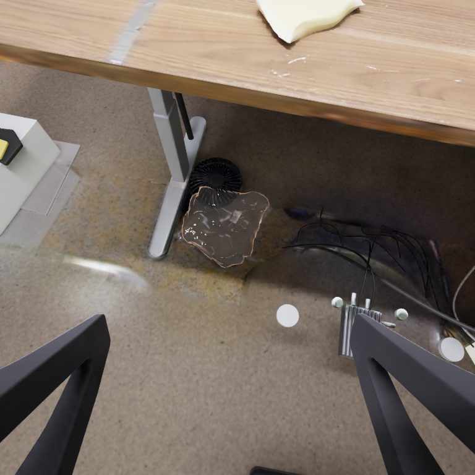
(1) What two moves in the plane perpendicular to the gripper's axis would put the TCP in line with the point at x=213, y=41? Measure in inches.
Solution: left by 0.7 in / up by 4.6 in
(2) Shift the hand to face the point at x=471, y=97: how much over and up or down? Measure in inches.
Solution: right by 10.1 in / up by 2.4 in
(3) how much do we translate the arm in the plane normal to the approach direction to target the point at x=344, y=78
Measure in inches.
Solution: right by 4.9 in / up by 3.1 in
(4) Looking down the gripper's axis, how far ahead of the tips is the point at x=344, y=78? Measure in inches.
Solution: 11.4 in
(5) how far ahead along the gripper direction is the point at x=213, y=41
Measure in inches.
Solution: 13.1 in
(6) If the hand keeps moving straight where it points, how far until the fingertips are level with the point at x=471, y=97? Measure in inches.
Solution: 10.6 in
